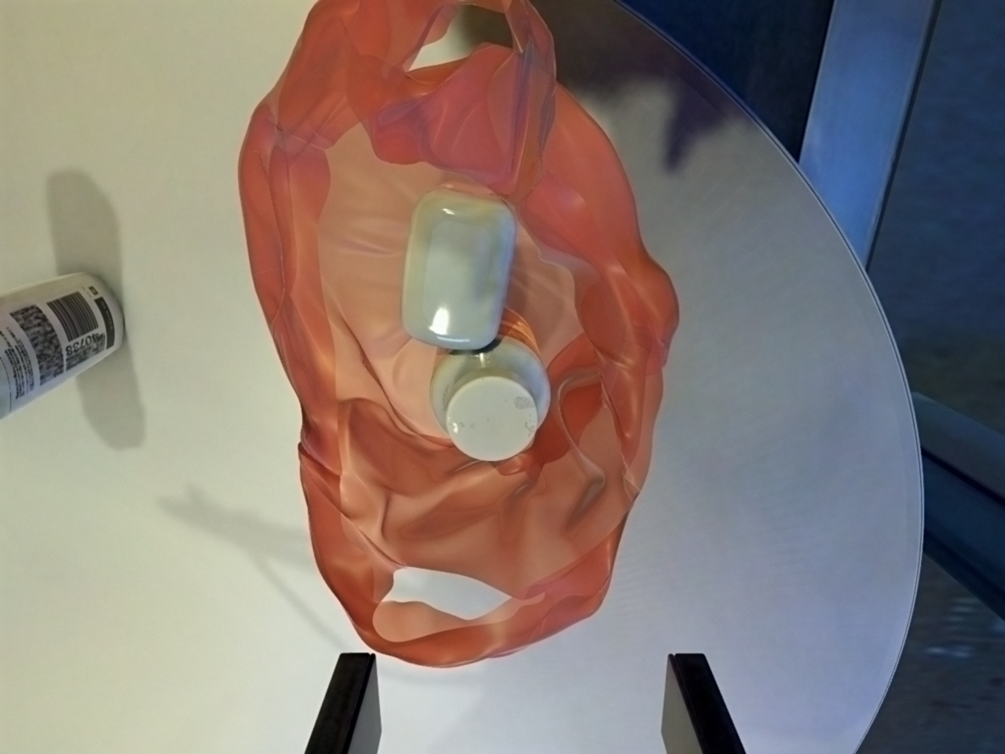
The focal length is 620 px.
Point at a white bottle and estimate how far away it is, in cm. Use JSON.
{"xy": [64, 338], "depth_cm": 28.9}
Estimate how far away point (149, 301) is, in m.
0.336
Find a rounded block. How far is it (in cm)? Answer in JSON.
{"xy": [451, 275], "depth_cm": 23.9}
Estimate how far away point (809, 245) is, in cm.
34.3
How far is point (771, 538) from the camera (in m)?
0.411
